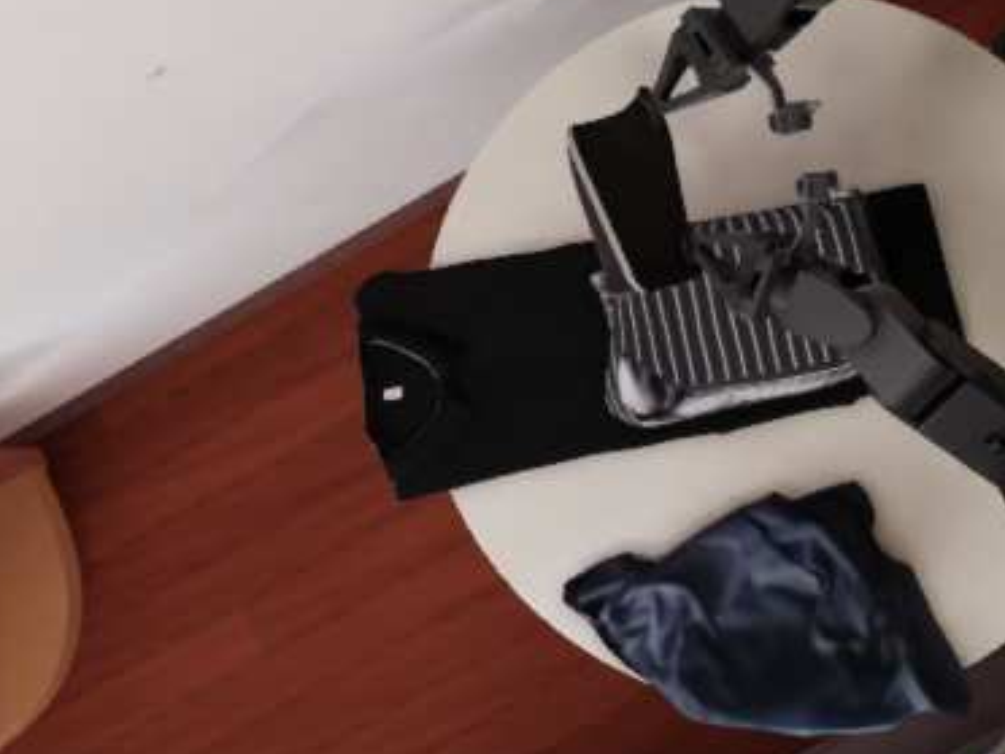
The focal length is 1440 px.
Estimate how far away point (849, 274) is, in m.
1.247
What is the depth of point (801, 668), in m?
1.561
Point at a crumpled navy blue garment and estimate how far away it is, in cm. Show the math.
Location: (755, 633)
Opposite edges: (656, 688), (919, 583)
Size in pixels = √((919 − 656)² + (688 − 583)²) = 283 px
Actual size ≈ 30.9 cm
Distance = focal length × actual size ÷ size in pixels = 1440 × 30.9 ÷ 283 = 157.2 cm
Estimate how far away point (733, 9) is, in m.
1.226
